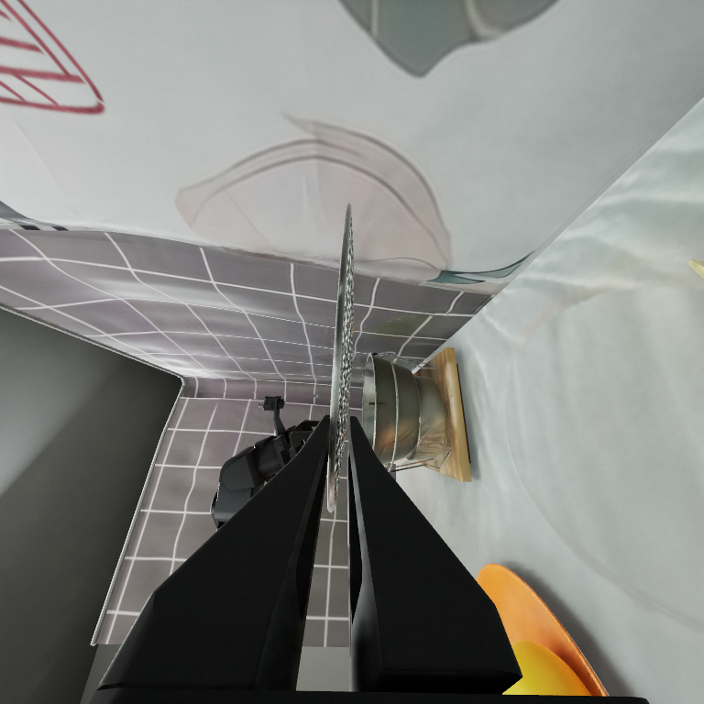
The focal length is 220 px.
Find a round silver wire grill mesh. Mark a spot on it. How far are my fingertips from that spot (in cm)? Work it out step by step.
Where the fingertips would meet: pixel (339, 426), depth ≈ 10.7 cm
Round silver wire grill mesh: pixel (346, 257), depth ≈ 10.4 cm
Forward = object depth - fingertip depth = 10.4 - 10.7 = -0.3 cm
Right of the fingertips ≈ 0.3 cm
Down from the fingertips ≈ -8.2 cm
Total distance = √(forward² + right² + down²) = √((-0.3)² + 0.3² + (-8.2)²) = 8.2 cm
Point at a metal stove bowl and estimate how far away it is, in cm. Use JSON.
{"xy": [401, 433], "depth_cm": 35.0}
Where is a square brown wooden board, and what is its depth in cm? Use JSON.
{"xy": [459, 461], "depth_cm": 32.1}
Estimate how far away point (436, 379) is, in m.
0.415
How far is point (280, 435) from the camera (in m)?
0.376
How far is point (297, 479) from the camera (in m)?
0.059
